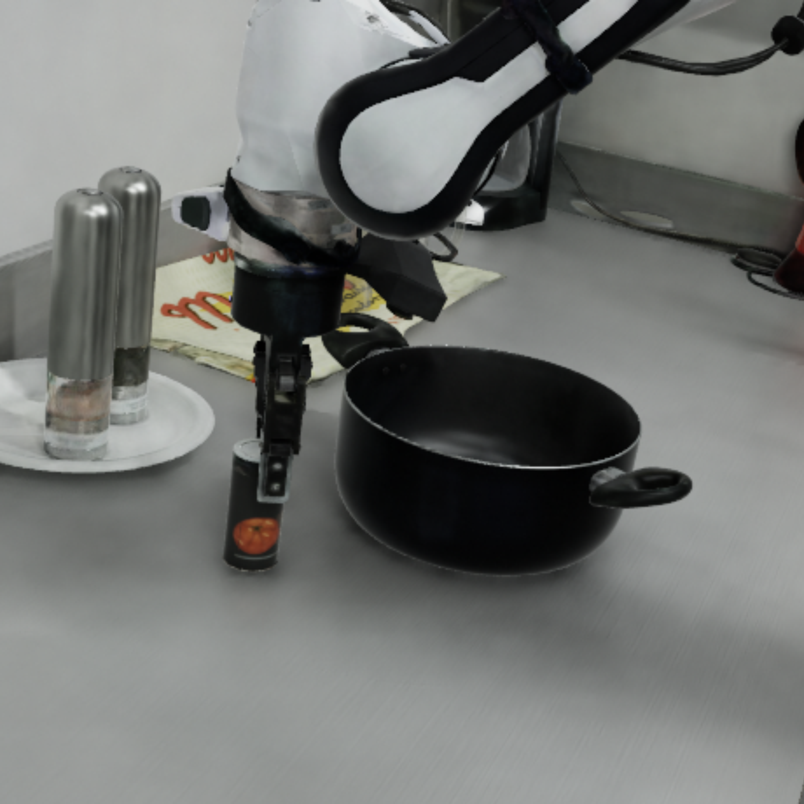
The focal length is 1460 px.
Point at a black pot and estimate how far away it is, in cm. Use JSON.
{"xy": [455, 499], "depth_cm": 107.6}
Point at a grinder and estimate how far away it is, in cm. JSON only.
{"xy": [79, 423], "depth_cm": 116.3}
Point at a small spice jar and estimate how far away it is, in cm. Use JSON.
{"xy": [242, 537], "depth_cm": 105.7}
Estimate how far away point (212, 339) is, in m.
1.454
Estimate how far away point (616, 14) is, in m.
0.822
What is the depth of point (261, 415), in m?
0.997
